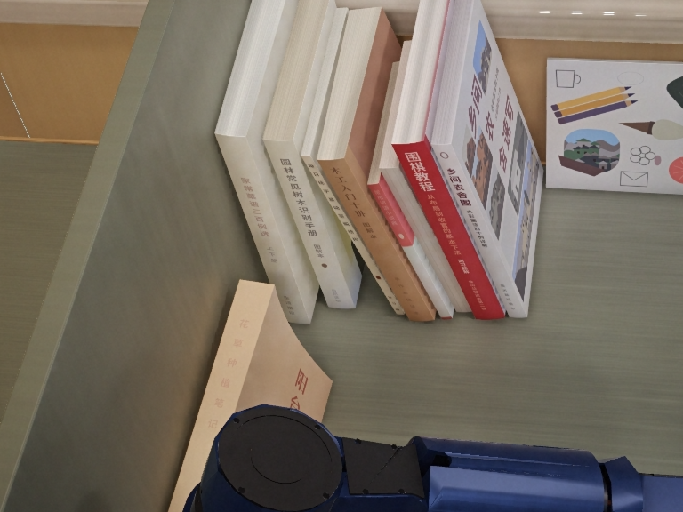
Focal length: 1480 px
depth at the point at 70,333: 87.3cm
the white photo cover book at 473,122 distance from lens: 117.6cm
the point at 70,333 → the white photo cover book at 473,122 length: 42.9cm
depth of the point at 532,356: 127.0cm
